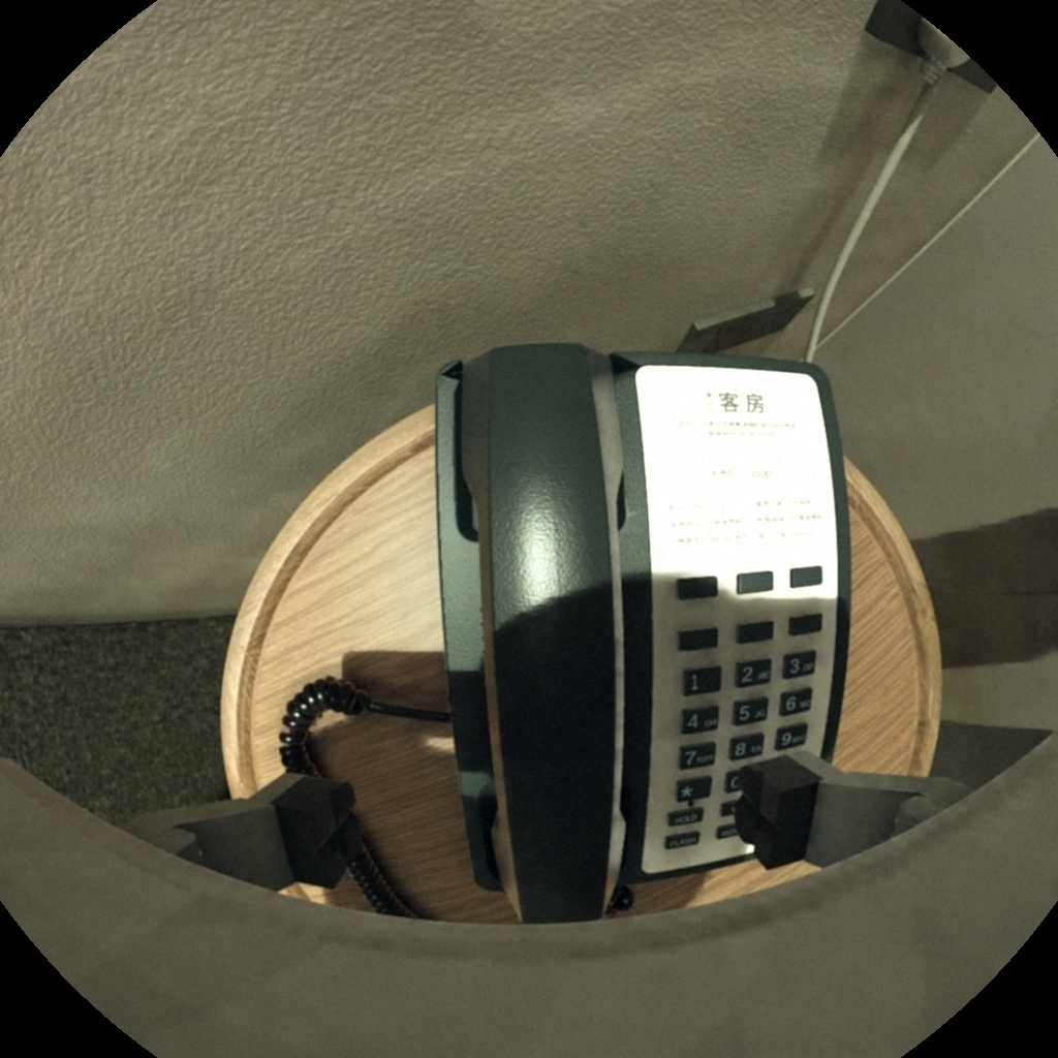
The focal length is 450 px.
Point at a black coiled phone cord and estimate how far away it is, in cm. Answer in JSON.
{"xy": [321, 688], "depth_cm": 16.6}
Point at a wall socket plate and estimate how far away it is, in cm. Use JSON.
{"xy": [742, 325], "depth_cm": 38.5}
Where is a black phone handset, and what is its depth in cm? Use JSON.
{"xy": [543, 631], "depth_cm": 9.8}
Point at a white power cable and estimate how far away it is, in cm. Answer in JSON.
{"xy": [836, 273], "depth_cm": 22.4}
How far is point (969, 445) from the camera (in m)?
0.396
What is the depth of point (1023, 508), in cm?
32.7
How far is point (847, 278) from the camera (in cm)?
36.7
